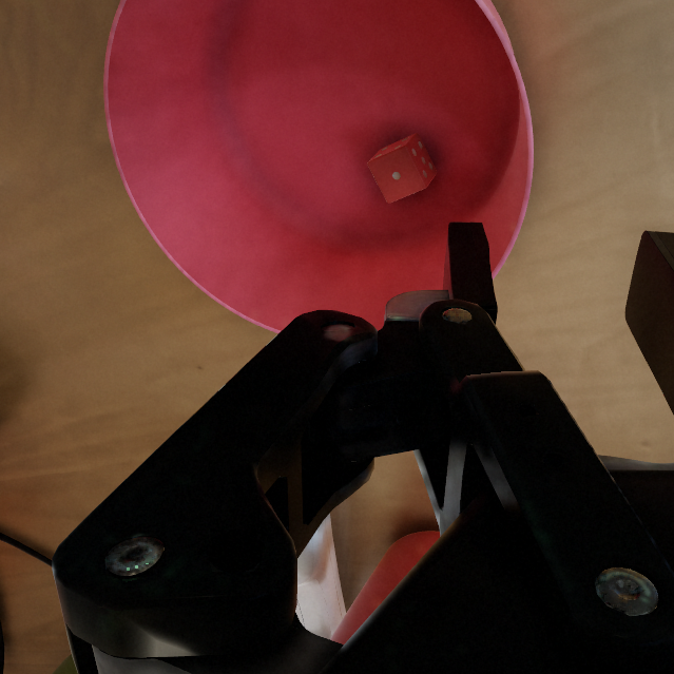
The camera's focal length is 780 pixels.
end effector lateral offset to the red die - left: 34 mm
range to point (334, 244) from gripper tips - 111 mm
L/R offset from the jaws to point (442, 43) - left: 21 mm
end effector advance needed to reach the red die - 74 mm
Euclidean distance to point (479, 10) from fingertips - 92 mm
